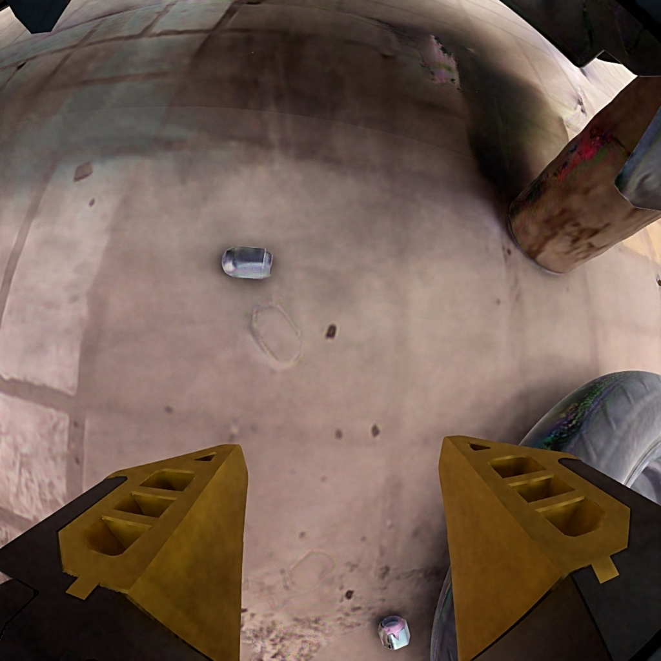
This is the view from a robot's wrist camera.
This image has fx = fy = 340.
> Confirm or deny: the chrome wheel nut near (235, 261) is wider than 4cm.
no
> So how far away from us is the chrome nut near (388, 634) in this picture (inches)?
approximately 6.0in
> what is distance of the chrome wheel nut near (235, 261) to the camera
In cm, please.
approximately 19.0cm
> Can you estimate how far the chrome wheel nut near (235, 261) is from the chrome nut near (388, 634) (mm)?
approximately 253mm
